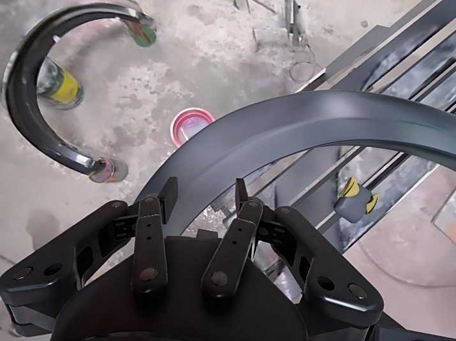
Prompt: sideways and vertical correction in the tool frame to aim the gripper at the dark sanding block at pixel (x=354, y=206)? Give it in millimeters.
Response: Right 275 mm, down 133 mm

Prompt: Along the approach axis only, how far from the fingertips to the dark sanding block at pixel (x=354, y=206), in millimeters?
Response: About 179 mm

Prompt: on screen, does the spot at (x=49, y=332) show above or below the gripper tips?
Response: Below

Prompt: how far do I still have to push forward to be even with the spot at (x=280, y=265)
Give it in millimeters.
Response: About 147 mm

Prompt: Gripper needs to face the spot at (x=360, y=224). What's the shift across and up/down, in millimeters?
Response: Right 294 mm, down 174 mm

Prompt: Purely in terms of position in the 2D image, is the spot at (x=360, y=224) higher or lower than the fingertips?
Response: Lower

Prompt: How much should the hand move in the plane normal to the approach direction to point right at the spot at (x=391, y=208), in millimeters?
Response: Right 360 mm, down 146 mm

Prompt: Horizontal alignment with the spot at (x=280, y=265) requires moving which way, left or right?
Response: Right

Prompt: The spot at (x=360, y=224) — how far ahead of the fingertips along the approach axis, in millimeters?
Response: About 179 mm

